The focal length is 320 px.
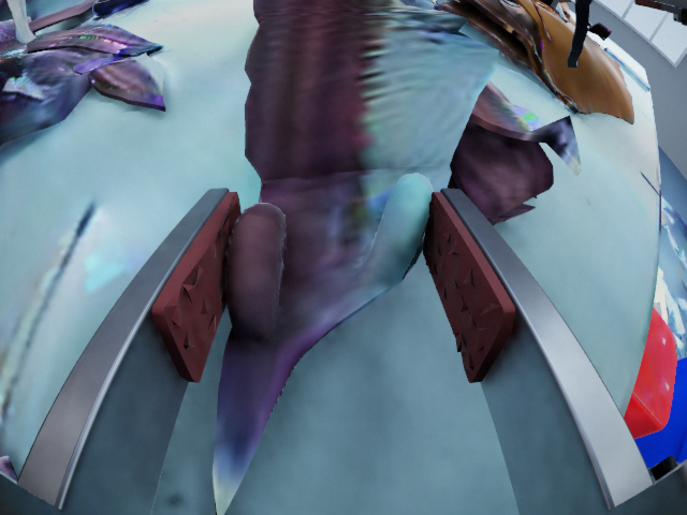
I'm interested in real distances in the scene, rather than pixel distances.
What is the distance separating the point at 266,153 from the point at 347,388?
0.235 feet

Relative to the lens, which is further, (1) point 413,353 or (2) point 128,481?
(1) point 413,353

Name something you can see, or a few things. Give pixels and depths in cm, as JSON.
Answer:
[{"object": "long maroon strip", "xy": [339, 115], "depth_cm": 8.8}]

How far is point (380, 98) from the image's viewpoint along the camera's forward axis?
8.7 cm

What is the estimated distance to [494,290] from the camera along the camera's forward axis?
4.1 cm

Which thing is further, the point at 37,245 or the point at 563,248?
the point at 563,248

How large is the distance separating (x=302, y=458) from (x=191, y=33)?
0.835 ft

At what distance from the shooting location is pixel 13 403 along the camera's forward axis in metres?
0.058

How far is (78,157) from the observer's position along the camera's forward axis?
0.353 ft

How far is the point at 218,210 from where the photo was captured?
61 millimetres

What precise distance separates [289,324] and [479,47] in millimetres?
98

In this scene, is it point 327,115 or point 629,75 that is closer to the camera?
point 327,115

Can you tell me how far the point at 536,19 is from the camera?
0.200 m

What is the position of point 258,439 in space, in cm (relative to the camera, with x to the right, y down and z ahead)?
(-1.5, 3.3, 5.0)

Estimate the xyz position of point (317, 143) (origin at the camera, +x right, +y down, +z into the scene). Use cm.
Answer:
(-0.8, -3.4, 9.1)

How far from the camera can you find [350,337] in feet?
0.308

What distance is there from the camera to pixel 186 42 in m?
0.166

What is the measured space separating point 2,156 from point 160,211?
0.128m
